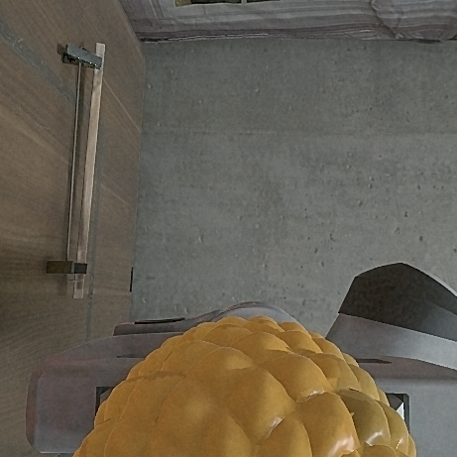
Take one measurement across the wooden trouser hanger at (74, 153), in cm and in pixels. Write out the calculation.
True size ≈ 29.6 cm
Edge pixels: (65, 276), (83, 45)
Size in pixels = √((83 - 65)² + (276 - 45)²) = 232 px
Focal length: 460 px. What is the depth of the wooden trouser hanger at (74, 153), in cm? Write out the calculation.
Distance from the camera = focal length × true size / size in pixels = 460 × 29.6 / 232 = 58.7 cm
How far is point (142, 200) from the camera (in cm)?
98.5
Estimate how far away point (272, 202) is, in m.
0.980
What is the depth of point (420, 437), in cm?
19.4
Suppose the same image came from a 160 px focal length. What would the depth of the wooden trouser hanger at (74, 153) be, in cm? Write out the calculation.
Distance from the camera = focal length × true size / size in pixels = 160 × 29.6 / 232 = 20.4 cm
